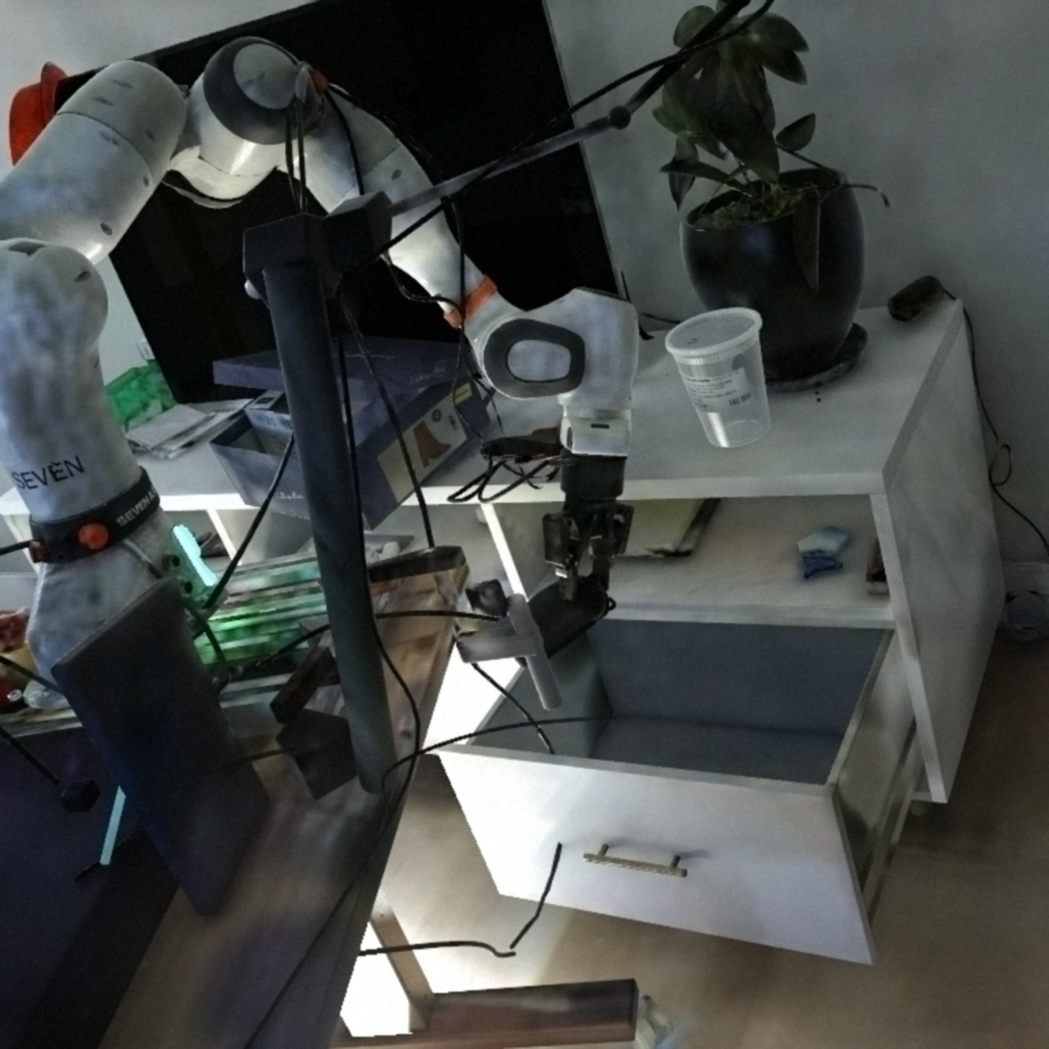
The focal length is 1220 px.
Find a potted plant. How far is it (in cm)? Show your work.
Position in the image: (758, 254)
Endpoints: (680, 248), (836, 168)
Apparent size = sqrt((836 - 680)**2 + (248 - 168)**2) = 175 px
Physical size ~ 22.6 cm
Distance = focal length * physical size / apparent size = 1220 * 22.6 / 175 = 157.6 cm
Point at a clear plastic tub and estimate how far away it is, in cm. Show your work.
Position in the image: (717, 377)
Endpoints: (692, 403), (764, 385)
Apparent size = sqrt((764 - 692)**2 + (403 - 385)**2) = 74 px
Physical size ~ 9.0 cm
Distance = focal length * physical size / apparent size = 1220 * 9.0 / 74 = 148.4 cm
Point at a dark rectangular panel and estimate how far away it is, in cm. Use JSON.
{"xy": [126, 697], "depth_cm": 84.5}
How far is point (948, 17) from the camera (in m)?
1.556
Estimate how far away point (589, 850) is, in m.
1.524
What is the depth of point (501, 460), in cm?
147.7
